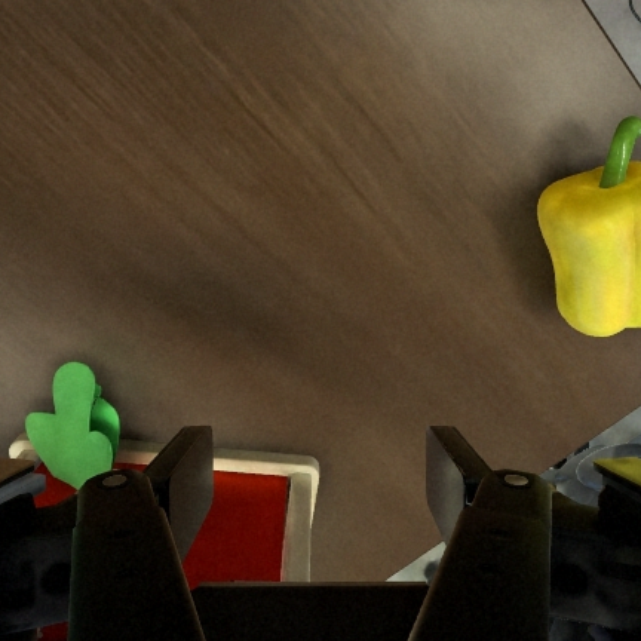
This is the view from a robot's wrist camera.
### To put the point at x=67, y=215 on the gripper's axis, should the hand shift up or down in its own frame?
up

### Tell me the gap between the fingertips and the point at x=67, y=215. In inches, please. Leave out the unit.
5.6

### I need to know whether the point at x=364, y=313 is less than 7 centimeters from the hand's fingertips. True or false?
False.

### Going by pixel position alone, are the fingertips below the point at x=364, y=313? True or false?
True.

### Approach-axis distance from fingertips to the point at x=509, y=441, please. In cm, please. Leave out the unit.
10.6

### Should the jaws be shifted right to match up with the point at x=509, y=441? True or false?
True.

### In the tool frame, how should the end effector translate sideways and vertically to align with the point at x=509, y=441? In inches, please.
3.6 right and 1.2 down

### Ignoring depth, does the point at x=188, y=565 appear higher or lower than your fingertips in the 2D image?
Lower.

